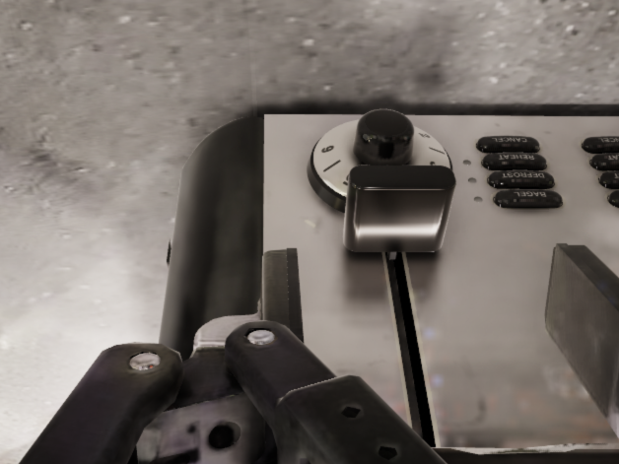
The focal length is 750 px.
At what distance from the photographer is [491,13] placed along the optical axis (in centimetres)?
27.6

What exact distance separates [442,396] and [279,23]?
151mm

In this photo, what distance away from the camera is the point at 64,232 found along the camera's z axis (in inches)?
13.66

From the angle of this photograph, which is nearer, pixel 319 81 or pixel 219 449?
pixel 219 449

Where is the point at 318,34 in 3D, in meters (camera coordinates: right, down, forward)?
(0.004, -0.074, 0.280)

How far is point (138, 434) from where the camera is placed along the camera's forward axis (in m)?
0.105

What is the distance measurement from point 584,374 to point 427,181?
0.267ft

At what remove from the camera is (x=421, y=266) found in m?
0.231

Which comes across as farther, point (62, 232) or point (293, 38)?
point (62, 232)

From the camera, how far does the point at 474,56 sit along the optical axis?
28.9 cm

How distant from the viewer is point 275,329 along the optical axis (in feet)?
0.405

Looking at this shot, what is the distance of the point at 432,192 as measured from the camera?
0.216m

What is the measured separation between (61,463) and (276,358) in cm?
3.6

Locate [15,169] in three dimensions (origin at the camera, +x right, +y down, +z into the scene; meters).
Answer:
(-0.126, -0.027, 0.320)

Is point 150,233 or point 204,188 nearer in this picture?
point 204,188

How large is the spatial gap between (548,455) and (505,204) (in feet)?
0.529

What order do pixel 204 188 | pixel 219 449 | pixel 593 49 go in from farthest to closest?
pixel 593 49, pixel 204 188, pixel 219 449

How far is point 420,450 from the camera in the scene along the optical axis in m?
0.088

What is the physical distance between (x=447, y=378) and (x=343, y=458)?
12.0 centimetres

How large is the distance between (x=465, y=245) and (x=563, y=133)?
7.8 cm

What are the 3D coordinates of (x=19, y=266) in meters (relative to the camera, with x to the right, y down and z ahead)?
(-0.141, 0.017, 0.362)

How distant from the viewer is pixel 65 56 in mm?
282

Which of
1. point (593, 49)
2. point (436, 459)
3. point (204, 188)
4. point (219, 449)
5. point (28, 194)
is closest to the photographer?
point (436, 459)
